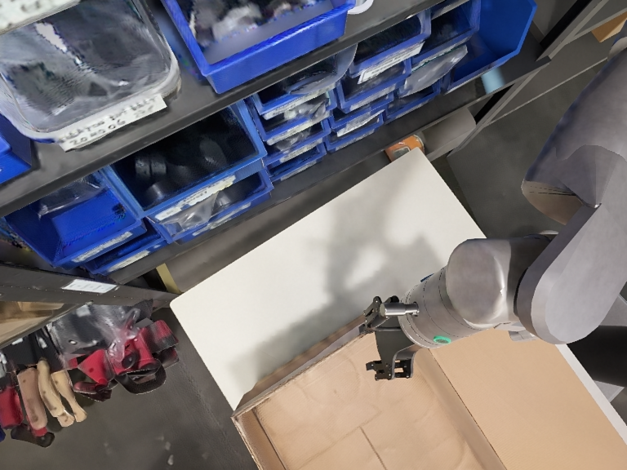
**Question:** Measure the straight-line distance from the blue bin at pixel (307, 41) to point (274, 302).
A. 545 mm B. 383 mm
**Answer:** A. 545 mm

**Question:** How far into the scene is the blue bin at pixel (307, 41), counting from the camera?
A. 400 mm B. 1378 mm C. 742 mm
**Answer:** A. 400 mm

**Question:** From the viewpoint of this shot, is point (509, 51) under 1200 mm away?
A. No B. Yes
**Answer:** B. Yes

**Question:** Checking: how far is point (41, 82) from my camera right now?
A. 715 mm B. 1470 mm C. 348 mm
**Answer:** C. 348 mm

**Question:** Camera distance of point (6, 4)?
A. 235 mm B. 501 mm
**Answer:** A. 235 mm

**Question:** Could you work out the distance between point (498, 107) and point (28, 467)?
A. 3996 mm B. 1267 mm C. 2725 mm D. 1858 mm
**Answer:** D. 1858 mm

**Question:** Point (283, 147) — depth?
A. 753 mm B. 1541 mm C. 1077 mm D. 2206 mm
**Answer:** A. 753 mm

